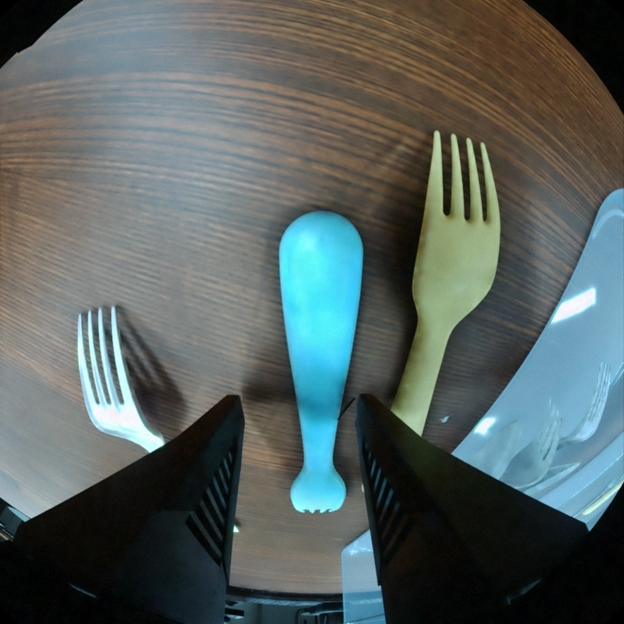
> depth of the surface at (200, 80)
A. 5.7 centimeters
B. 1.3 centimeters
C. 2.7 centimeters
A
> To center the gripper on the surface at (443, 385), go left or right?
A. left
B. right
B
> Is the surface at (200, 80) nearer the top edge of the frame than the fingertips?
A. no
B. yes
B
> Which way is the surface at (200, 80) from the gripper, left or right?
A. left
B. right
A
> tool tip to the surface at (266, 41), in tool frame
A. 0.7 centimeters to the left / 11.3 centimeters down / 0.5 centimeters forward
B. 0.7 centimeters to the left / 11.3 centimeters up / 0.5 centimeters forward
B
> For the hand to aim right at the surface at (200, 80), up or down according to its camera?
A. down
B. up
B
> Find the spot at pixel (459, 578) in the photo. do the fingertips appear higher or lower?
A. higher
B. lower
A
